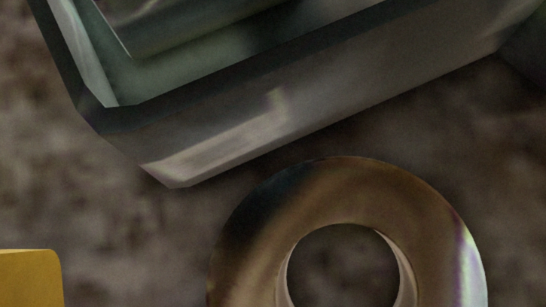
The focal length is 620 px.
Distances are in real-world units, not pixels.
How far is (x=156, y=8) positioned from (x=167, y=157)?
0.03 metres

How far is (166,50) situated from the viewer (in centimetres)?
11.9

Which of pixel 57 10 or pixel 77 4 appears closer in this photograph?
pixel 57 10

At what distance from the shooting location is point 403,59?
0.394ft

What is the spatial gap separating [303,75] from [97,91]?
0.03 metres

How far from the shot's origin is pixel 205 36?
0.393 ft

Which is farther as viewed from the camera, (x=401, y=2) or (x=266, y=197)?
(x=266, y=197)

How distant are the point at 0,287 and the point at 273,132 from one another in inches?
2.79

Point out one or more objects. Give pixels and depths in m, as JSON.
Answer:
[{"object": "tape roll", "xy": [355, 191], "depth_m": 0.119}]

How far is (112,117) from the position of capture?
3.52 inches

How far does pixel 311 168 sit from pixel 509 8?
1.92 inches

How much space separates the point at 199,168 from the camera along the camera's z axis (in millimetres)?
132

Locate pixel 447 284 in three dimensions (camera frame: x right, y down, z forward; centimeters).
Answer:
(3.3, 2.4, 11.5)

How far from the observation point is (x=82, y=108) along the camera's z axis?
0.293 feet

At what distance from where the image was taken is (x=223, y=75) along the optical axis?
0.299 ft

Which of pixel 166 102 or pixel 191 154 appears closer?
pixel 166 102

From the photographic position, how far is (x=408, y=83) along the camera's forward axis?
0.14 meters

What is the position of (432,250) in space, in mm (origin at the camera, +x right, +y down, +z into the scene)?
(30, 18, 116)
